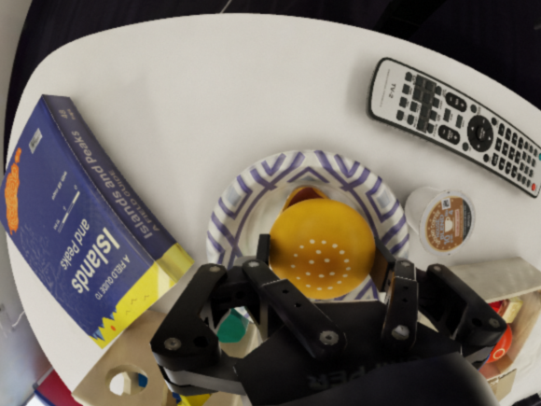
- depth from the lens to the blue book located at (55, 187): 18 cm.
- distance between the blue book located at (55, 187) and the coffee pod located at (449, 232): 34 cm.
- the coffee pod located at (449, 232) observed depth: 14 cm.
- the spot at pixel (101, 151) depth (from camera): 21 cm.
